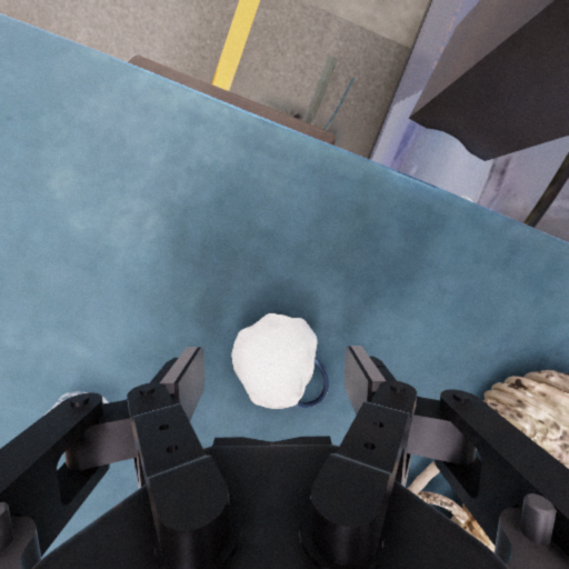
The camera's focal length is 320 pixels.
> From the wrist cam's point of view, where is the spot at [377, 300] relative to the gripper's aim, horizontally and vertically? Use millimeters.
Right 56mm; up 24mm.
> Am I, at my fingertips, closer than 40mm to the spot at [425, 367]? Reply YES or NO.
NO.
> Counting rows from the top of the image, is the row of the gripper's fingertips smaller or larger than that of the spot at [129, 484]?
Smaller.
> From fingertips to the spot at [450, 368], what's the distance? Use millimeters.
106mm.
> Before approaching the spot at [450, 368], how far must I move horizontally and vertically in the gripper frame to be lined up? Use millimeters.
Right 101mm; down 16mm.
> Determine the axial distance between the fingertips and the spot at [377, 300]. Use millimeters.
28mm.
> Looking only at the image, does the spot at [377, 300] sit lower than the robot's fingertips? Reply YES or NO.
NO.
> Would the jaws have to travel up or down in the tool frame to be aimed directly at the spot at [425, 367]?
Down.
